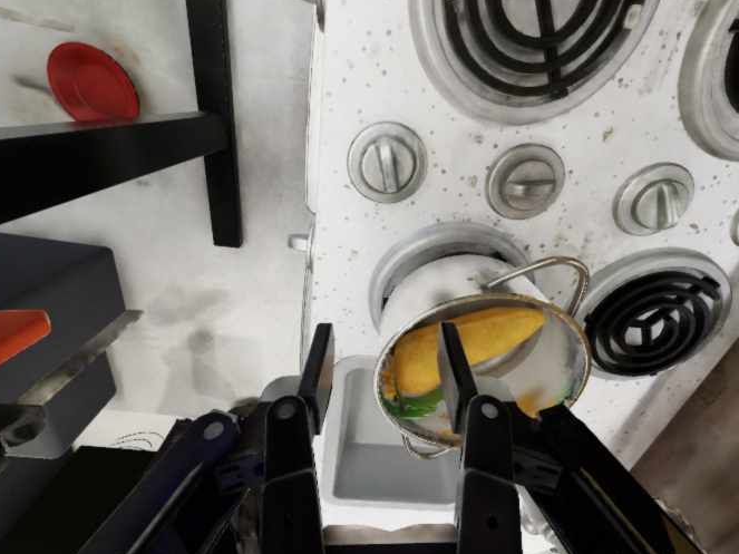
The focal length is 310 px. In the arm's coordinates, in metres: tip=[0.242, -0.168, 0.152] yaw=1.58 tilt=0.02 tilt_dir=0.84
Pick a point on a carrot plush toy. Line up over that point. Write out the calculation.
Carrot plush toy: pixel (410, 372)
Spot straight below the gripper: (381, 240)
Gap right in the image ~ 0.017 m
Gap up in the image ~ -0.069 m
Image right, in the arm's axes = (cos(yaw), sin(yaw)) = (cos(1.58), sin(1.58)) = (-0.009, 1.000)
Image up, in the arm's axes = (-sin(yaw), cos(yaw)) = (-1.000, -0.009)
Move = gap right * image right + gap up * image up = 0.017 * (-0.009, 1.000) + (-0.069) * (-1.000, -0.009) = (0.069, 0.018) m
Goal = tip + move = (0.242, -0.168) + (0.069, 0.018) = (0.311, -0.150) m
Length of the move = sqrt(0.069**2 + 0.018**2) = 0.071 m
Lined up before the move (within 0.02 m)? 0.071 >= 0.02, so no
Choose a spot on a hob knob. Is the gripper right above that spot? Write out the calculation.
Hob knob: pixel (379, 161)
Spot straight below the gripper: (381, 240)
Gap right in the image ~ -0.002 m
Gap up in the image ~ 0.061 m
Image right, in the arm's axes = (cos(yaw), sin(yaw)) = (cos(1.58), sin(1.58)) = (-0.009, 1.000)
Image up, in the arm's axes = (-sin(yaw), cos(yaw)) = (-1.000, -0.009)
Move = gap right * image right + gap up * image up = -0.002 * (-0.009, 1.000) + 0.061 * (-1.000, -0.009) = (-0.061, -0.003) m
Goal = tip + move = (0.242, -0.168) + (-0.061, -0.003) = (0.181, -0.171) m
Length of the move = sqrt((-0.061)**2 + (-0.003)**2) = 0.061 m
Lined up (within 0.02 m)? 0.061 >= 0.02, so no
